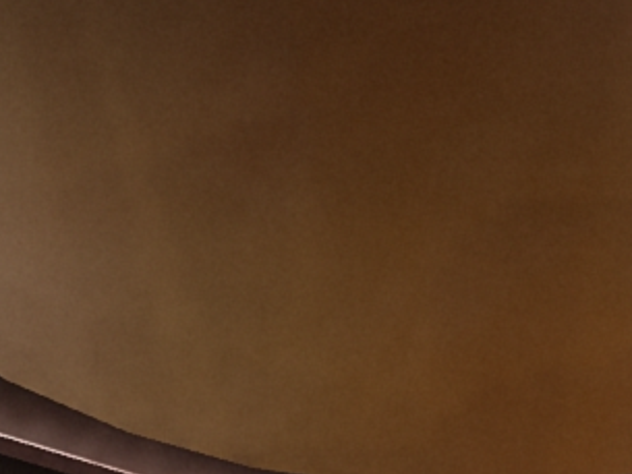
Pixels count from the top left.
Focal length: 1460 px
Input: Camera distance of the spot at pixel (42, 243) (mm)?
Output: About 81 millimeters from the camera.
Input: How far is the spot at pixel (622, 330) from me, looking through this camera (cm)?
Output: Roughly 8.2 centimeters from the viewpoint.
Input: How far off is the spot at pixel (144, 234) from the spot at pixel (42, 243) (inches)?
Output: 0.2 inches or so.
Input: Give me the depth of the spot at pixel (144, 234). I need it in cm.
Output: Its depth is about 8.1 centimeters.
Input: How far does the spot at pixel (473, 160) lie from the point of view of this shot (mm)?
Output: Maybe 78 millimeters.
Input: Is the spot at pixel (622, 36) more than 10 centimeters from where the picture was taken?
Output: no
